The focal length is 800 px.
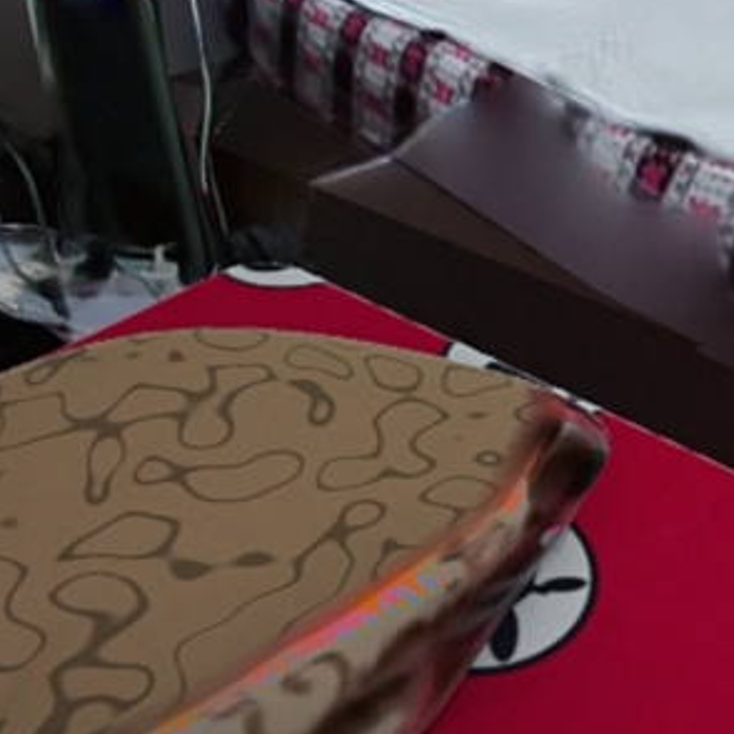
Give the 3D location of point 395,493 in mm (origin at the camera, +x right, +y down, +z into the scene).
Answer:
(13, 56, 346)

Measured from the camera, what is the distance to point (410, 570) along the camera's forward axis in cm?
29.2

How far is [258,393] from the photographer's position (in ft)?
1.357

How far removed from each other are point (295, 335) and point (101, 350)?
0.329 feet

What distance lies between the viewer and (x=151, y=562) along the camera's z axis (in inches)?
12.82

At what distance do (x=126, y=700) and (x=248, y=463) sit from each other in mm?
130

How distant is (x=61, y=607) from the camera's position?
31.1 centimetres

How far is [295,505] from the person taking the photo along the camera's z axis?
1.134 ft

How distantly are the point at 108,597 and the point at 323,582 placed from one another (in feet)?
0.271

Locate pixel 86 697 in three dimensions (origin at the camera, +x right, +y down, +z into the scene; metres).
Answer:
(-0.093, 0.111, 0.267)

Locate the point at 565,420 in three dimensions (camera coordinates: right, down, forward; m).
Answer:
(0.097, 0.027, 0.382)

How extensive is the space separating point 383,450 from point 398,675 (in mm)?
125

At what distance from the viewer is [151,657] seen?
0.278m

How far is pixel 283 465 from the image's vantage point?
0.368 metres

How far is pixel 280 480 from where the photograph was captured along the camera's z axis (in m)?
0.360

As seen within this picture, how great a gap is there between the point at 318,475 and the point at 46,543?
0.112 meters

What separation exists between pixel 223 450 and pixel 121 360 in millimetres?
96

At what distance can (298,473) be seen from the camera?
363 mm
